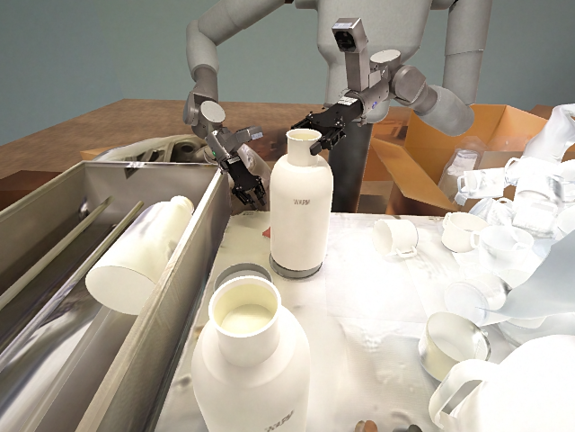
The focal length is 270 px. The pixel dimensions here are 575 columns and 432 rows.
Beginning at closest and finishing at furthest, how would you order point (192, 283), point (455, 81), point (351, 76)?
point (351, 76) → point (192, 283) → point (455, 81)

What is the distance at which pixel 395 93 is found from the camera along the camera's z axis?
21.41 inches

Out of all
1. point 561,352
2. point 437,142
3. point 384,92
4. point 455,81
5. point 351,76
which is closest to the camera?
point 561,352

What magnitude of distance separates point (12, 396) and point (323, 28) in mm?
985

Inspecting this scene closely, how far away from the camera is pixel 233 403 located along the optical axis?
225 mm

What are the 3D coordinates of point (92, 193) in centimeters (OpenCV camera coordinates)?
(-65.7, -7.7, 90.2)

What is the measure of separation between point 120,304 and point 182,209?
0.731ft

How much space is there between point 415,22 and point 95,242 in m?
1.056

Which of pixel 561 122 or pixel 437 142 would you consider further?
pixel 437 142

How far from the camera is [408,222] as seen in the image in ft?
2.147

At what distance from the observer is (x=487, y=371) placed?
0.890 ft

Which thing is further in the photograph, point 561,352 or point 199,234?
point 199,234

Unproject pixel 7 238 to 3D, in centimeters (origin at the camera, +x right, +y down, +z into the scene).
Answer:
(-66.7, 5.2, 63.6)

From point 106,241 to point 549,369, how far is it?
85.9cm

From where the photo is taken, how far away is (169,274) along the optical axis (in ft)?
1.556

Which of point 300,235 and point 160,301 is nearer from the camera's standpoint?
point 160,301

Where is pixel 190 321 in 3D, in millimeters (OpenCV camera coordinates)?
(-212, 230, 581)

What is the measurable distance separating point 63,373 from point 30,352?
199 millimetres

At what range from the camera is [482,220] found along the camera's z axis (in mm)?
682

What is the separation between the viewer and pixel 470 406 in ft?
1.094

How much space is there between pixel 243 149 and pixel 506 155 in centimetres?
106.9

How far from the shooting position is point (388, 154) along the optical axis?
44.96 inches

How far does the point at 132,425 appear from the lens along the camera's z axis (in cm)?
37.4
